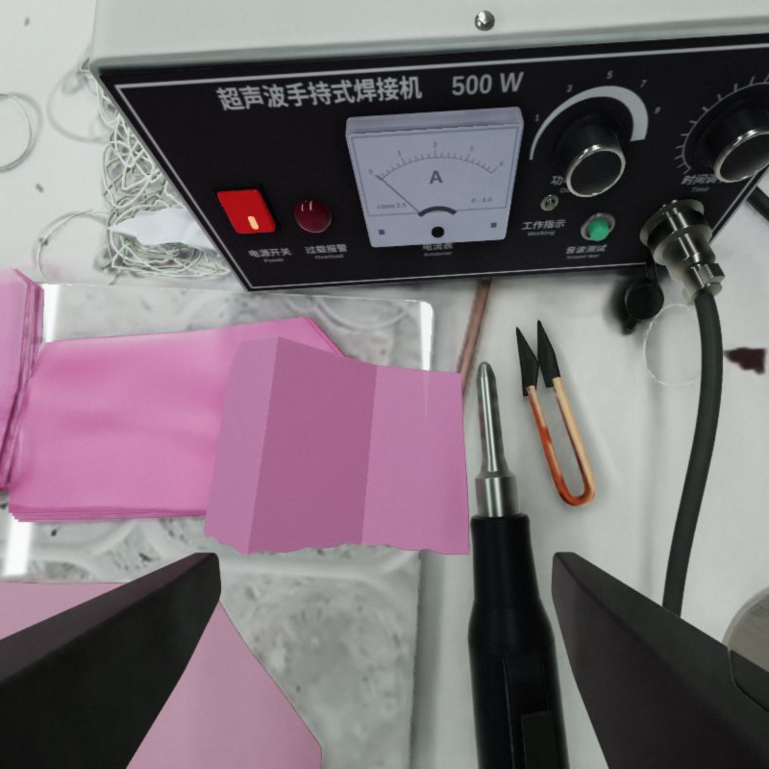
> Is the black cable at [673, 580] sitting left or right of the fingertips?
right
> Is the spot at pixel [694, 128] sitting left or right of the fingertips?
right
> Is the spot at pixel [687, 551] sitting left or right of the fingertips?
right
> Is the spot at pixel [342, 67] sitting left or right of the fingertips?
left
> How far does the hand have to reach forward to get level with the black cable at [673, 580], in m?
0.084
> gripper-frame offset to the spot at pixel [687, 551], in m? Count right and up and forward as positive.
(0.119, -0.045, 0.083)
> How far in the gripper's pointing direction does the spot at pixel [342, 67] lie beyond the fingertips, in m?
0.070
